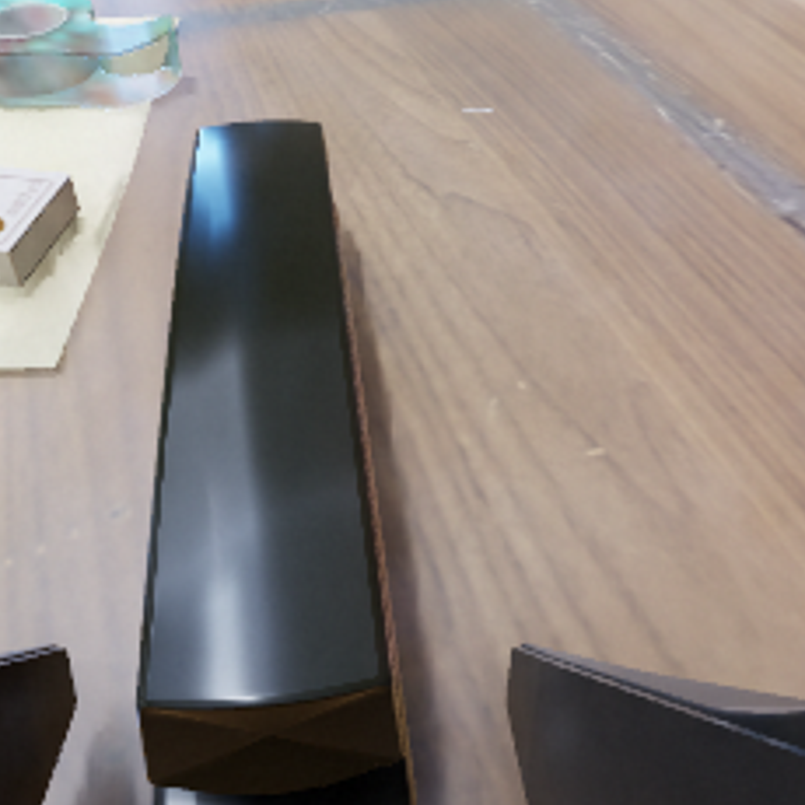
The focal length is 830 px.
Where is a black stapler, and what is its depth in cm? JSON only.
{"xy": [260, 736], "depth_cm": 9.5}
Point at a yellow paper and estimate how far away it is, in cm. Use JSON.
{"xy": [40, 320], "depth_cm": 20.2}
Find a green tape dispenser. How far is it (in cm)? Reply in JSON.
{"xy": [43, 68], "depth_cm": 27.0}
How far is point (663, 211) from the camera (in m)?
0.233
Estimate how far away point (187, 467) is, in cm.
11.1
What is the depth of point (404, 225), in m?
0.230
